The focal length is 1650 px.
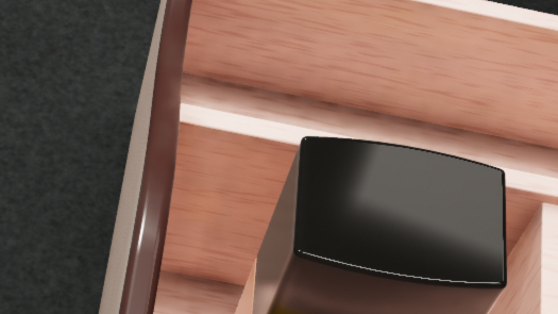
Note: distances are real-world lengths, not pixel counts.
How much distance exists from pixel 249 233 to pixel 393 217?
3.57 inches

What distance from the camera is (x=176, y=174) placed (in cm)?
34.2

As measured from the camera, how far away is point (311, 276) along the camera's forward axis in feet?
0.882

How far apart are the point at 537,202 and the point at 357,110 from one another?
84 millimetres

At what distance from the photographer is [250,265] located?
37.0 cm

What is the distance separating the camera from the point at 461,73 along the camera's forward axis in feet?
1.299

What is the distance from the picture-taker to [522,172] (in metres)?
0.336

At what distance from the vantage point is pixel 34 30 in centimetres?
46.2

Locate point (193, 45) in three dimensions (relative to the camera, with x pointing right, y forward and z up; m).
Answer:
(-0.021, 0.397, 0.027)

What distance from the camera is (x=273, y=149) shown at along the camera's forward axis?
1.086ft

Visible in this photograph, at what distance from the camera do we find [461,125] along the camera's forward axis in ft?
1.355

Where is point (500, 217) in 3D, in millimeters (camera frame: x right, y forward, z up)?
(37, 276, -10)

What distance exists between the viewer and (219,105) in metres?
0.404

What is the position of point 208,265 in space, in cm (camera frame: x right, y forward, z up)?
(-1.6, 37.2, -2.4)
